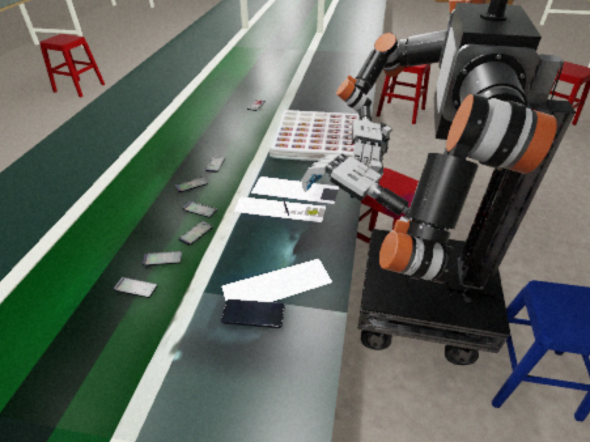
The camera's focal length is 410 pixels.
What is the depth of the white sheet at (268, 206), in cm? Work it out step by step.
Actual size ≈ 31.0 cm
Endpoints: (238, 203), (323, 214)
Apparent size = √((323 - 238)² + (214 - 203)²) = 86 px
Distance = focal length · actual size / apparent size = 410 · 31.0 / 86 = 147.8 cm
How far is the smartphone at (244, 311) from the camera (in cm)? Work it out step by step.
Actual size ≈ 16.4 cm
Endpoints: (223, 310), (283, 315)
Apparent size = √((283 - 223)² + (315 - 310)²) = 60 px
Distance = focal length · actual size / apparent size = 410 · 16.4 / 60 = 112.1 cm
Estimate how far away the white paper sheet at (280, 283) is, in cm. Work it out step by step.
Actual size ≈ 30.9 cm
Endpoints: (225, 299), (325, 271)
Apparent size = √((325 - 225)² + (299 - 271)²) = 104 px
Distance = focal length · actual size / apparent size = 410 · 30.9 / 104 = 121.8 cm
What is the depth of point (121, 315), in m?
1.130
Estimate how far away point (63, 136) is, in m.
1.856
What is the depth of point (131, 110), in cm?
204.7
